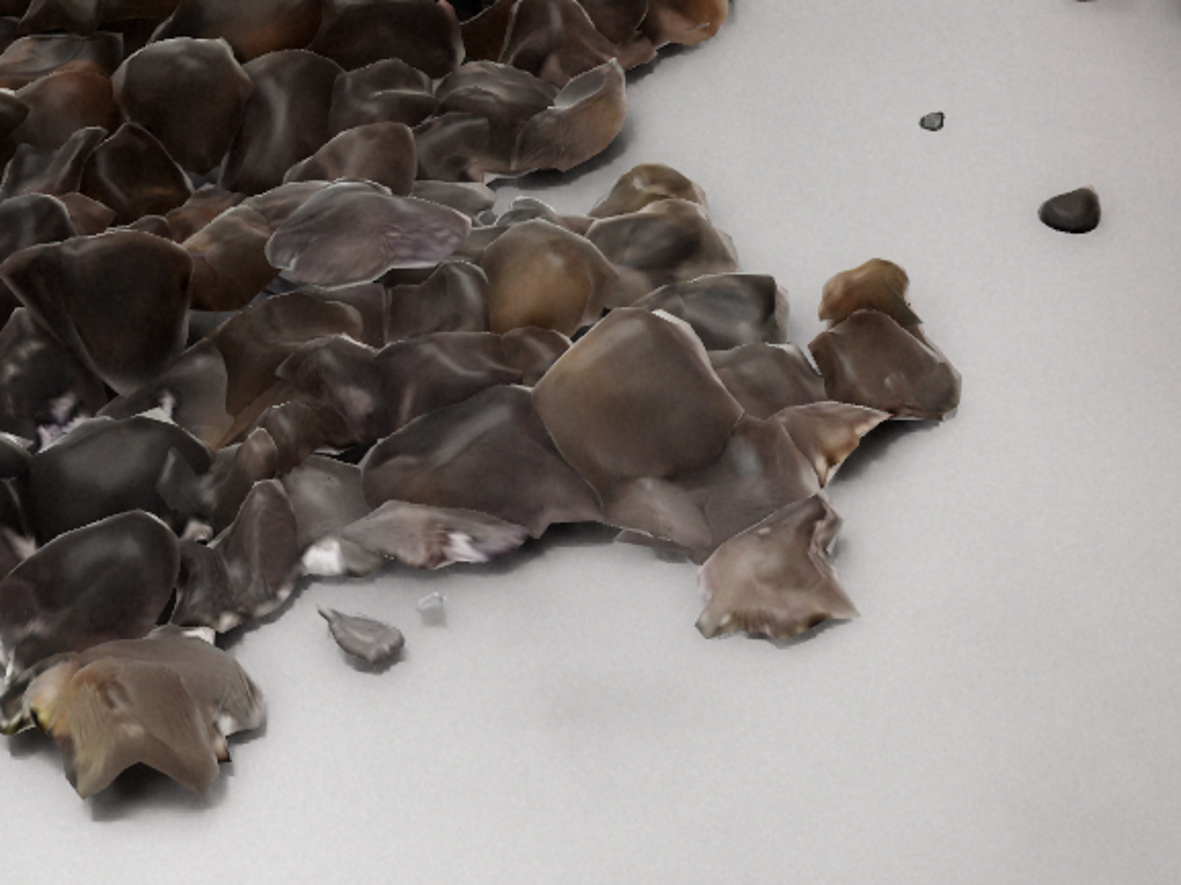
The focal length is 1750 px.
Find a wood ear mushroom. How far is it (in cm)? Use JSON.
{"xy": [197, 691], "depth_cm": 32.3}
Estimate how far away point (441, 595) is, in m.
0.352
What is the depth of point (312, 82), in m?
0.450
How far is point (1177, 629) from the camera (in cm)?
33.0
